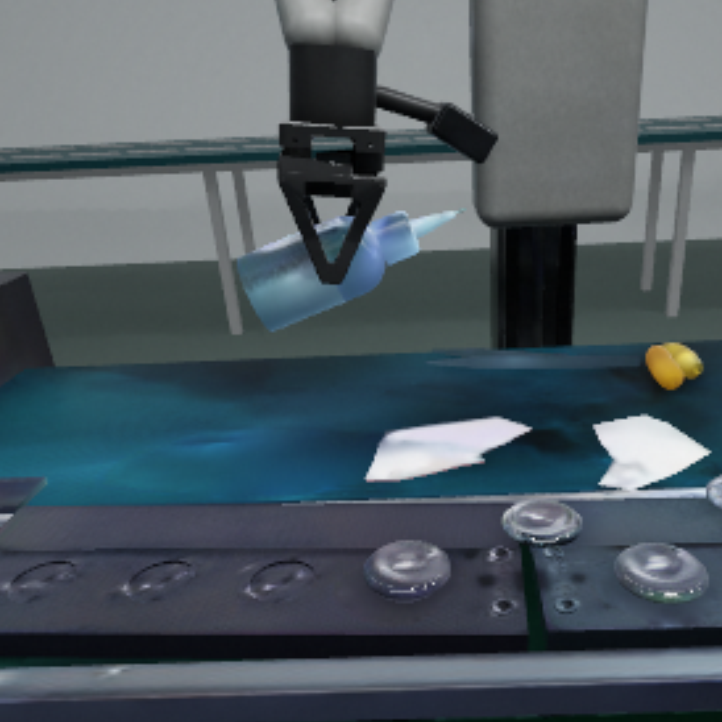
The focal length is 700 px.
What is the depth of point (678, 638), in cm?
27.6
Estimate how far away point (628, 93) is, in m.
0.70
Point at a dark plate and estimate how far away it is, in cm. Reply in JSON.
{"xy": [191, 578], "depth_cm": 31.6}
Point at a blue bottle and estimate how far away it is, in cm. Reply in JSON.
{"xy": [275, 288], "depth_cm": 47.9}
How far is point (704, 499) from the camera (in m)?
0.36
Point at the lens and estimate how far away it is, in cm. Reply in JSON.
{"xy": [644, 573], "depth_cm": 29.2}
